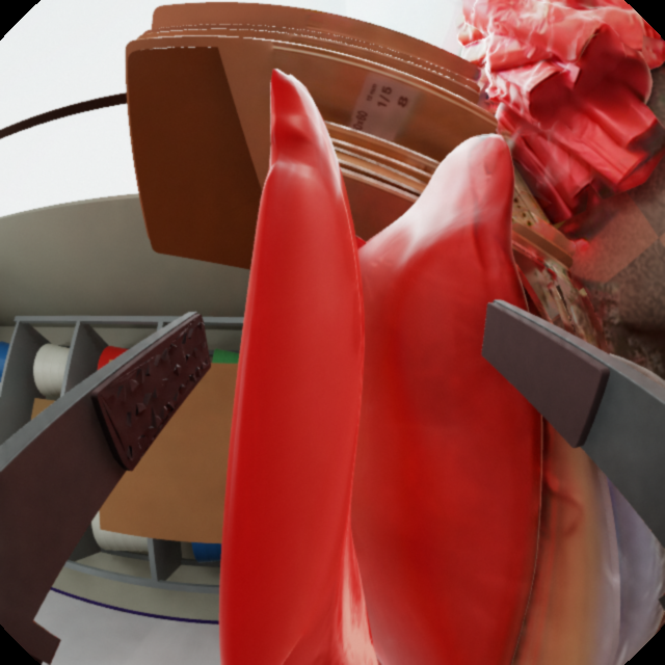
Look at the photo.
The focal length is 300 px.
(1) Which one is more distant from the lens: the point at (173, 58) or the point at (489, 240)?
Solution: The point at (173, 58)
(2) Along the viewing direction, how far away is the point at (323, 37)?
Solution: 14.9 in
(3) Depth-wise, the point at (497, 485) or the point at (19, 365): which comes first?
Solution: The point at (497, 485)
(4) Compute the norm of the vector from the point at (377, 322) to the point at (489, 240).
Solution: 2.9 in
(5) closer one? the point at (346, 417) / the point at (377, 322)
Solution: The point at (346, 417)
